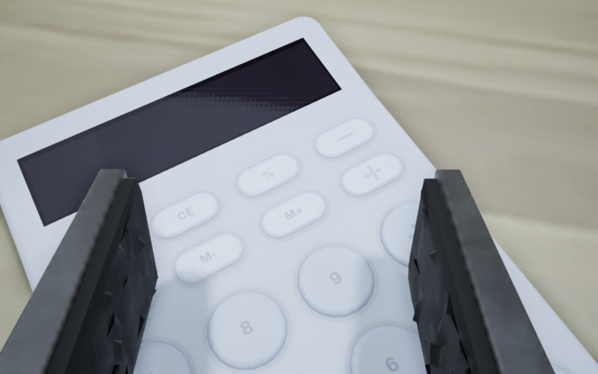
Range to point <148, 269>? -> About 4.0 in
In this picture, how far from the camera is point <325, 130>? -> About 5.4 in
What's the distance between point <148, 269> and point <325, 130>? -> About 2.2 in
